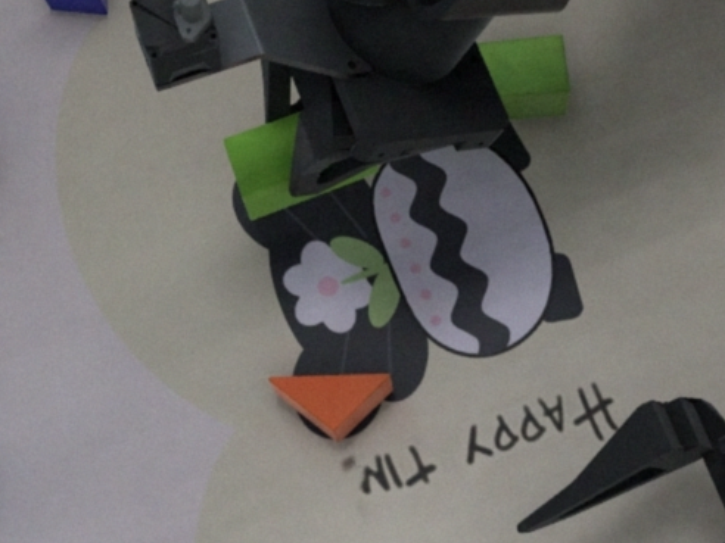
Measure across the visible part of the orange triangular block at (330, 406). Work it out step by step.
True size ≈ 2.9 cm
Edge pixels: (329, 375), (331, 438)
Size in pixels = sqrt((331 - 329)^2 + (438 - 375)^2) = 63 px
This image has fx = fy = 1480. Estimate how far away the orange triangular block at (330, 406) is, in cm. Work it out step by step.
Depth = focal length * true size / size in pixels = 1480 * 2.9 / 63 = 68.1 cm
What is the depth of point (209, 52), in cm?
50.4
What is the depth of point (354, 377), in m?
0.646
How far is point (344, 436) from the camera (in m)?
0.666
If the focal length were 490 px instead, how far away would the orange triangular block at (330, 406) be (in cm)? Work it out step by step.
Depth = focal length * true size / size in pixels = 490 * 2.9 / 63 = 22.6 cm
